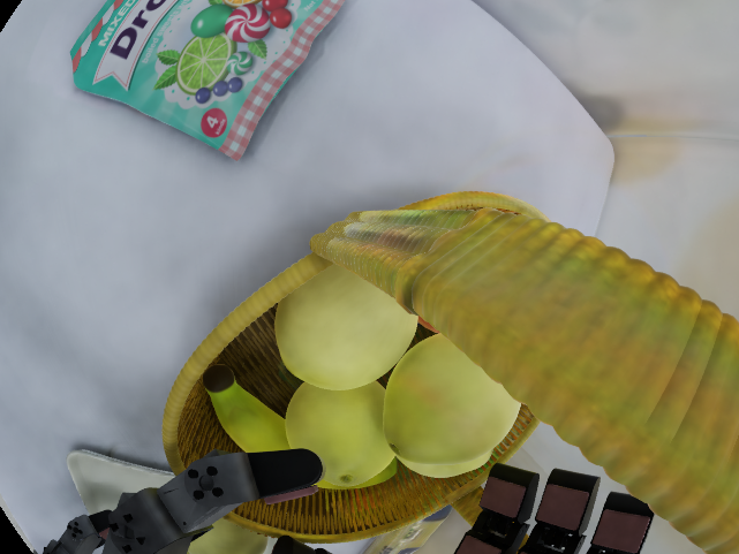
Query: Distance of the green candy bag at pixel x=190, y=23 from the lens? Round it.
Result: Approximately 11 cm
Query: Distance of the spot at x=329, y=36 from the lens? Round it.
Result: Approximately 16 cm
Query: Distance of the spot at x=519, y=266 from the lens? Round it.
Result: Approximately 3 cm
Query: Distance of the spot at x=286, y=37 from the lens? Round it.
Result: Approximately 14 cm
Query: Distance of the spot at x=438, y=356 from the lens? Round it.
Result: Approximately 15 cm
